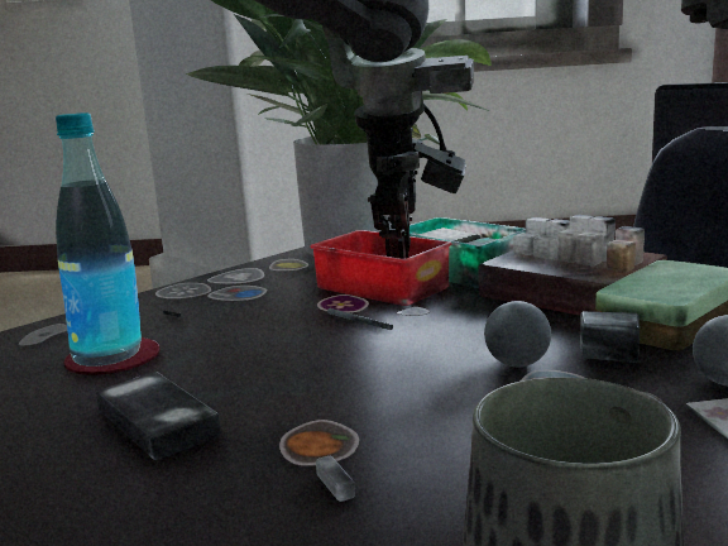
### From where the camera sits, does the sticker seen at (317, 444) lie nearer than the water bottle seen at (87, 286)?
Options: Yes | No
Yes

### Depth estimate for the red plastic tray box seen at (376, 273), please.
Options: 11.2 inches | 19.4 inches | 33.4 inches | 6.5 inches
33.4 inches

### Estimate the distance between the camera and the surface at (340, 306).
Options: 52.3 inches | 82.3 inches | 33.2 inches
33.2 inches

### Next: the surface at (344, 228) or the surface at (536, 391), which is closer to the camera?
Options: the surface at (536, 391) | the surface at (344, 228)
the surface at (536, 391)

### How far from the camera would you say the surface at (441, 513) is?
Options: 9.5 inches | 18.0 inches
18.0 inches

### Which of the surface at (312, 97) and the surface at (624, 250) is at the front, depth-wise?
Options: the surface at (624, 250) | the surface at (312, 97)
the surface at (624, 250)

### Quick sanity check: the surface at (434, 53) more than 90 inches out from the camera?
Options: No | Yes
No

